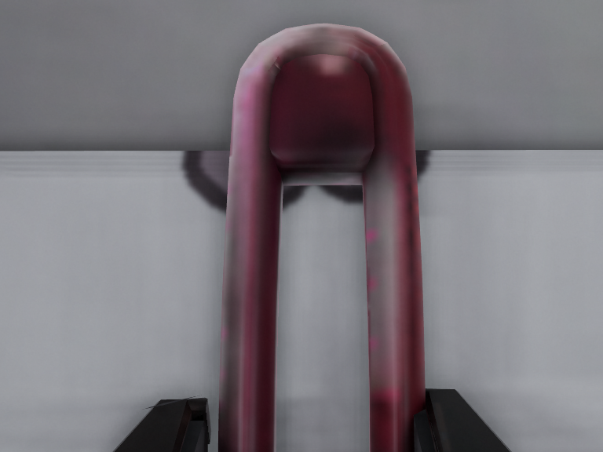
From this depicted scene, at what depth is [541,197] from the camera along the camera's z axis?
0.122 m

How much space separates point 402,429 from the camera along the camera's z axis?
89 millimetres

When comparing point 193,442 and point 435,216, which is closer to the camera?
point 193,442

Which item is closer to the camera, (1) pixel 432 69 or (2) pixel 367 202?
(2) pixel 367 202

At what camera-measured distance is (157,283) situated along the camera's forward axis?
11.9 centimetres

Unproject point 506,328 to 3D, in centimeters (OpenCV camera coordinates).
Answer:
(2.5, 1.3, 11.7)

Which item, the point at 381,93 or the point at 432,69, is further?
the point at 432,69

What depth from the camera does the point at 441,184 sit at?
0.123 metres

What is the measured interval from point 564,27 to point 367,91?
50 mm

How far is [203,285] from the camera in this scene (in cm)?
11.9

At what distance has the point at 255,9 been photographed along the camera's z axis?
135mm

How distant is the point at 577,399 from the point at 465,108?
0.140 feet

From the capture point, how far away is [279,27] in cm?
13.5

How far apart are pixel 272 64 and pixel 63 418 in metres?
0.049

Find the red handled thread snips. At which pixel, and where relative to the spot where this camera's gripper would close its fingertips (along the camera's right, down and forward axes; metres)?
(309, 76), offset (-0.001, -0.034, 0.002)

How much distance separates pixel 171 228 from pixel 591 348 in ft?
0.178

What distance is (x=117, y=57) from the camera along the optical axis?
134 millimetres

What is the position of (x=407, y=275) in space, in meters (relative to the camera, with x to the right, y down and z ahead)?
(0.010, 0.005, 0.093)
